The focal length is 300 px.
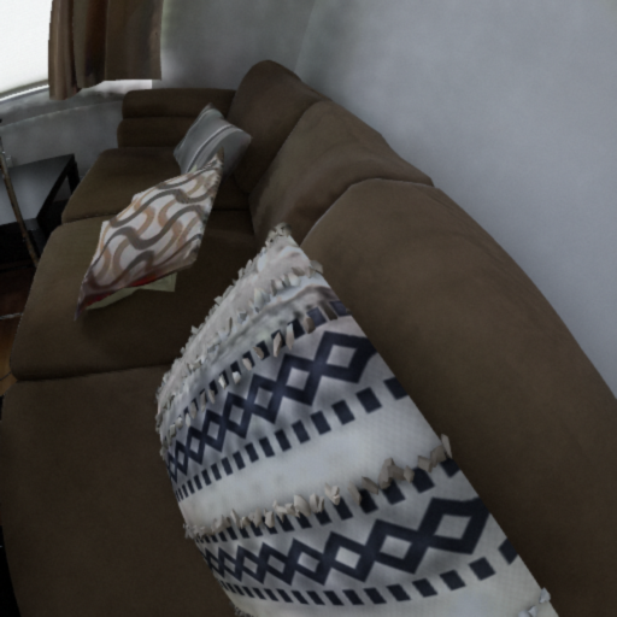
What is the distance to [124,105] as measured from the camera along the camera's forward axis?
40.94 inches

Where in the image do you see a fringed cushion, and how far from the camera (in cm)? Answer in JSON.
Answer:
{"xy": [333, 438], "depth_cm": 21.6}

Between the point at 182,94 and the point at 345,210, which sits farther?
the point at 182,94

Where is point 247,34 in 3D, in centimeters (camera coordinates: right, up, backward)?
(-33.6, 151.4, -114.7)

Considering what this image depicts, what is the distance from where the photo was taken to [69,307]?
55.9 cm

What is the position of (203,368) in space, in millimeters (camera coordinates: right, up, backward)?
(-117, -66, -316)

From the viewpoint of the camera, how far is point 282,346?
26.3cm

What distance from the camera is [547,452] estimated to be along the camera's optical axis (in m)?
0.198

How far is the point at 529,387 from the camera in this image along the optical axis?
0.231 m

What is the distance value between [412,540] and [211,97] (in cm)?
164.4

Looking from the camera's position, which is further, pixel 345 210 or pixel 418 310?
pixel 345 210

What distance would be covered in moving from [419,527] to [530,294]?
29.9cm

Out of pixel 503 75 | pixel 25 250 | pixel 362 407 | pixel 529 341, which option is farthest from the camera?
pixel 25 250

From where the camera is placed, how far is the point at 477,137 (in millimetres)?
588

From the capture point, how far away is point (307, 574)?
18.8 cm

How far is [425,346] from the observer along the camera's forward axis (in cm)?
30.0

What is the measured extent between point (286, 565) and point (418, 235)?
370 millimetres

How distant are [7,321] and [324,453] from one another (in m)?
1.521

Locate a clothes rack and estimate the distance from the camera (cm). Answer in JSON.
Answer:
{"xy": [25, 234], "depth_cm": 71.2}

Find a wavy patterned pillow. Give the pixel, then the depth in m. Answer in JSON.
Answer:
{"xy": [153, 250], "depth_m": 0.472}
